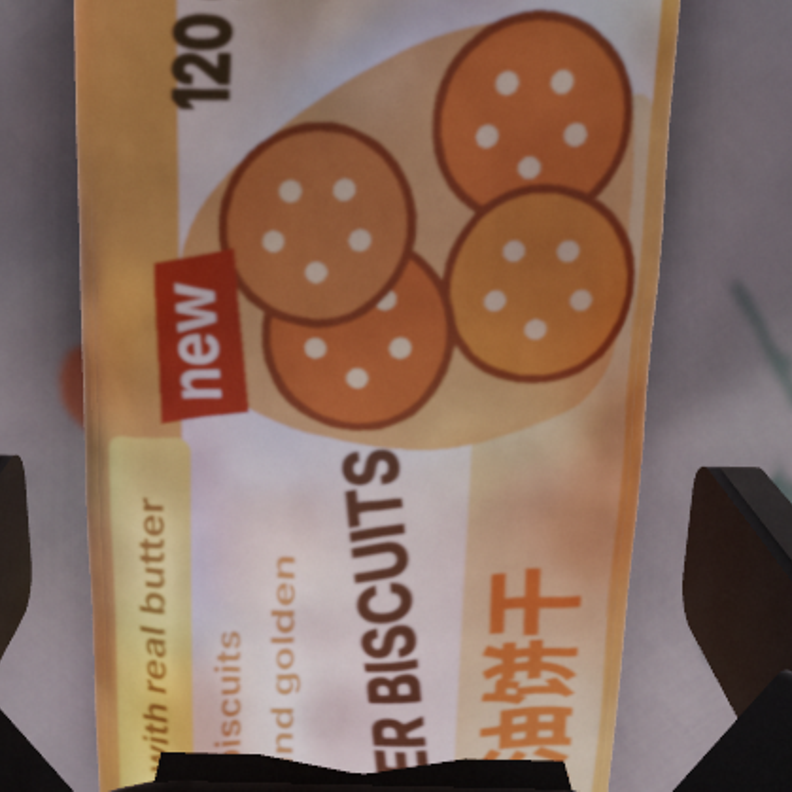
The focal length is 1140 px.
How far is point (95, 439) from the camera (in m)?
0.16
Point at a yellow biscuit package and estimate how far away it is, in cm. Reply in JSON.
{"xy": [386, 585], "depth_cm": 15.7}
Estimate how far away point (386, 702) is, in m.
0.16
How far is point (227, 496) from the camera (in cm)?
15.5
